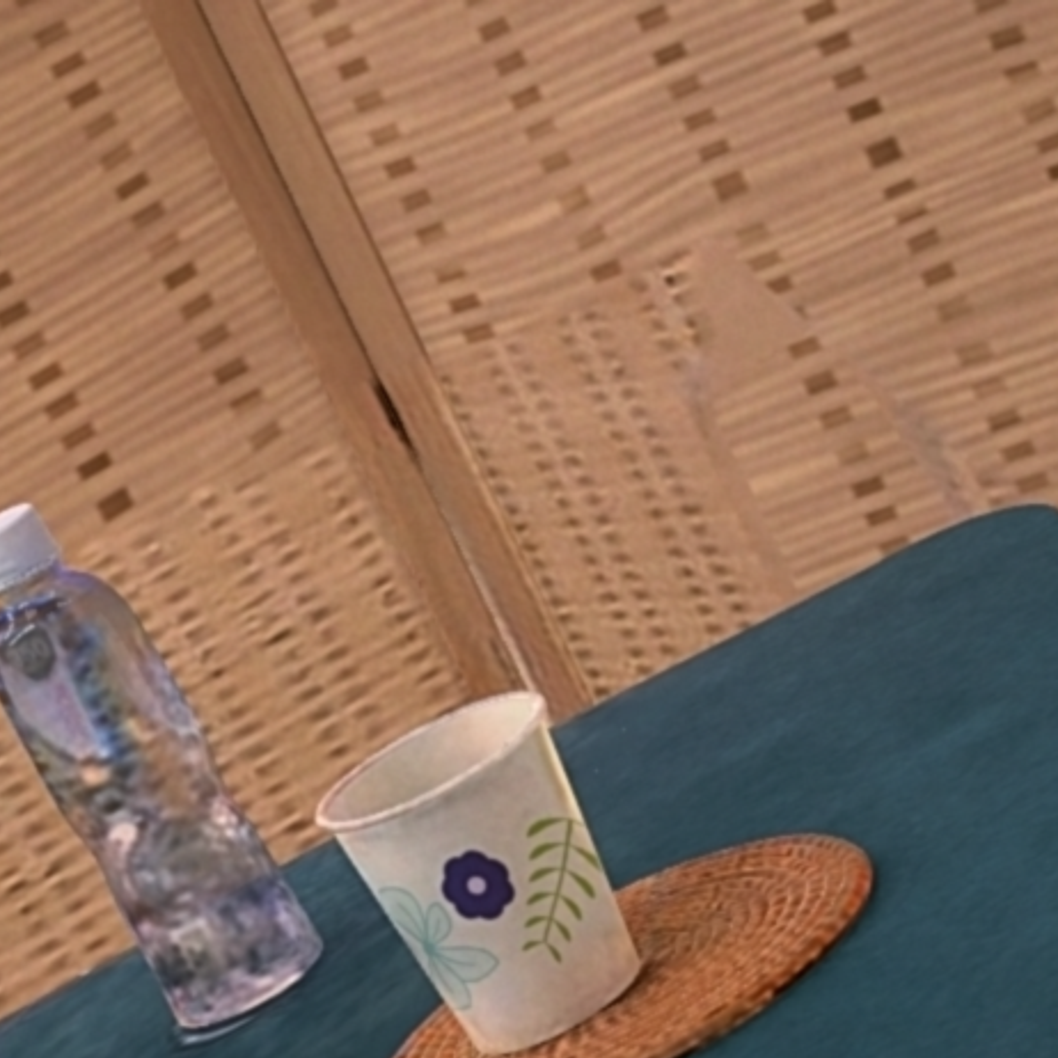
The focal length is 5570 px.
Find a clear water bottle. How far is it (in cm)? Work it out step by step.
Pixel: (90, 733)
Edges: (24, 581), (262, 1002)
Size in pixels = √((262 − 24)² + (1002 − 581)²) = 484 px
Actual size ≈ 15.2 cm
Distance = focal length × actual size ÷ size in pixels = 5570 × 15.2 ÷ 484 = 174.9 cm
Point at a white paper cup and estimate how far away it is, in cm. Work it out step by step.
Pixel: (509, 919)
Edges: (396, 927), (588, 831)
Size in pixels = √((588 − 396)² + (927 − 831)²) = 215 px
Actual size ≈ 6.0 cm
Distance = focal length × actual size ÷ size in pixels = 5570 × 6.0 ÷ 215 = 155.4 cm
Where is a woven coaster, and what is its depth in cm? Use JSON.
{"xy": [685, 924], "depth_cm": 158.9}
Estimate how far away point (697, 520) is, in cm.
218.0
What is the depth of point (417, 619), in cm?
224.0
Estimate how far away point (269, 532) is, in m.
2.220
